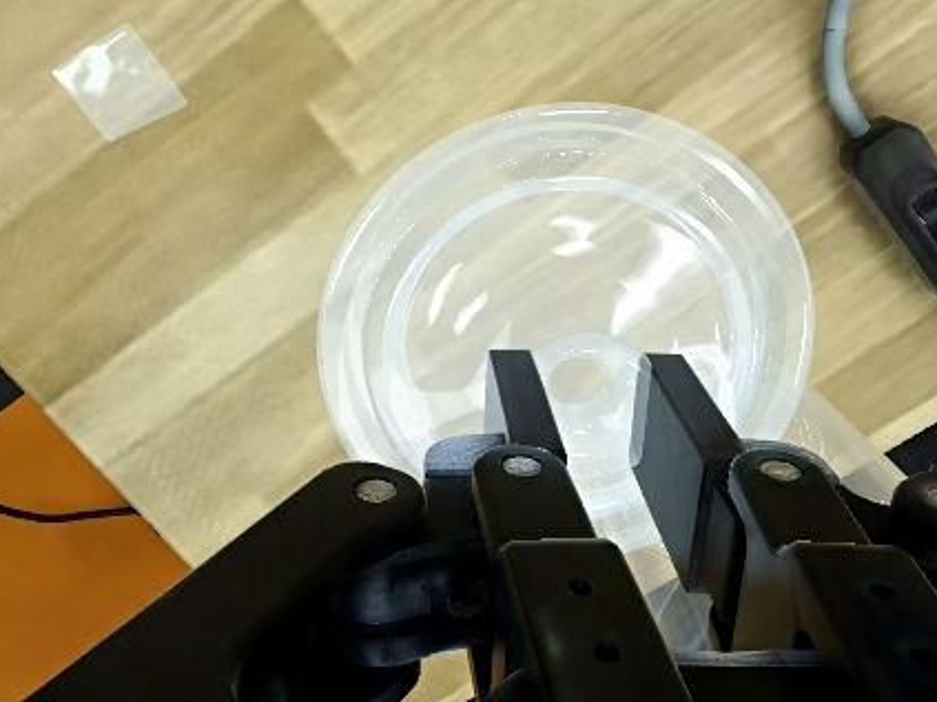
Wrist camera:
left or right of the jaws: the inline switch at (x=913, y=215)
right
How far ahead of the fingertips, in the direction they point, is the small translucent square in centimetres?
roughly 13.8 cm
Left or right of the claw is the small translucent square?
left
How far must you still advance to be level with the inline switch at (x=913, y=215) in centimetres?
roughly 11.7 cm
Up-down offset from the TCP line to the small translucent square, per the wrist camera in centimetres?
3.4 cm up
